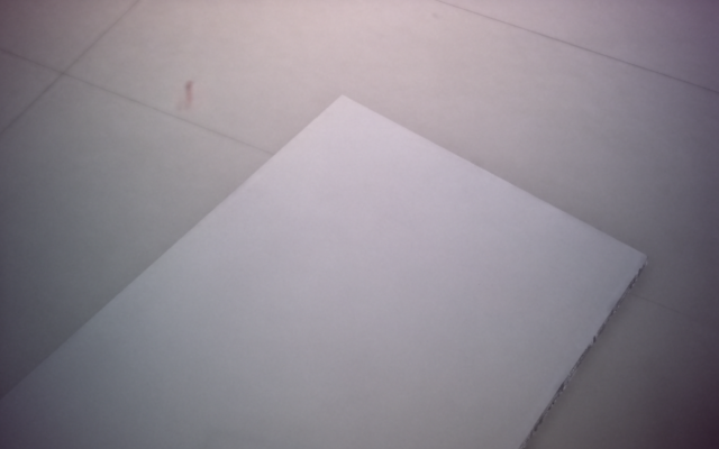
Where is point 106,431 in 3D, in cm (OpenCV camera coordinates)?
(-6.0, 4.9, 22.5)

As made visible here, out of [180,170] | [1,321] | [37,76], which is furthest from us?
[37,76]

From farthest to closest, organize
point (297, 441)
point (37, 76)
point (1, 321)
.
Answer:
point (37, 76)
point (1, 321)
point (297, 441)

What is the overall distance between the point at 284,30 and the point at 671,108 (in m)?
0.129

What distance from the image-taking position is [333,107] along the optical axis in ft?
0.966

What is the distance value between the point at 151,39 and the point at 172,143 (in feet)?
0.157

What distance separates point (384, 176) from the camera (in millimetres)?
277

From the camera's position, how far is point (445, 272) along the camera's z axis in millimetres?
256

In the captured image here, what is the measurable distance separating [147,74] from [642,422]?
0.183m

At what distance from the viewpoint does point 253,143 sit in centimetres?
28.6

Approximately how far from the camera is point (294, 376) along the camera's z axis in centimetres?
23.5

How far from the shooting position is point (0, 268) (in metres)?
0.254

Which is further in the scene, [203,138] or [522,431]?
[203,138]

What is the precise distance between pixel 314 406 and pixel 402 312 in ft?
0.117

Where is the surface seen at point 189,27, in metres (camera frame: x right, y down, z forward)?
(-0.057, -0.066, 0.317)

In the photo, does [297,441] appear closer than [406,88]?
Yes

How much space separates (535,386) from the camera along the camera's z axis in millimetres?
234

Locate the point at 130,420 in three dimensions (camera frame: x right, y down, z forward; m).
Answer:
(-0.055, 0.047, 0.227)

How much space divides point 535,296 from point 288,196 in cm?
7.5

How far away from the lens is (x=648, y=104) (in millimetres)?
303

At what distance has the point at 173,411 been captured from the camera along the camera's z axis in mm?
228

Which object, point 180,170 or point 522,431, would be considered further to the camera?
point 180,170

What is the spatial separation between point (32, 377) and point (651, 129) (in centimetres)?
19.6
